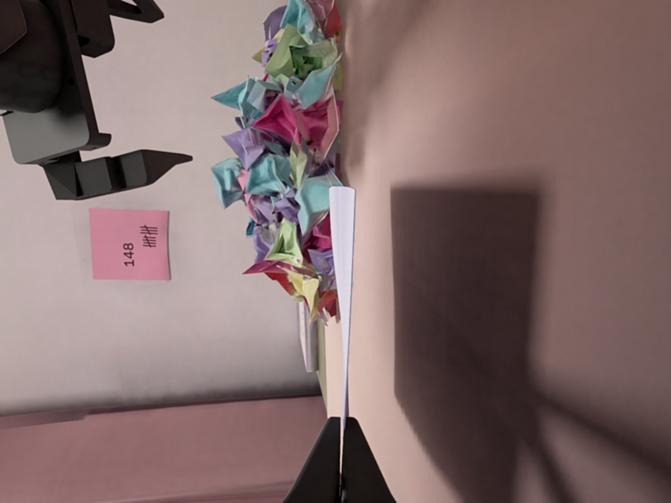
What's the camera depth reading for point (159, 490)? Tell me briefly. Along the camera's viewing axis, point (159, 490) is 634 mm out.
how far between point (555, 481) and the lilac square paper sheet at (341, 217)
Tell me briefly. Straight-line distance, point (555, 481) to the lilac square paper sheet at (341, 217): 98 mm.
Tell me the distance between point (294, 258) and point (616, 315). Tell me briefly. In the real scene, point (294, 258) and point (616, 315) are separated by 347 mm, point to point.
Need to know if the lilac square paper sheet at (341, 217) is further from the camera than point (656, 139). Yes.
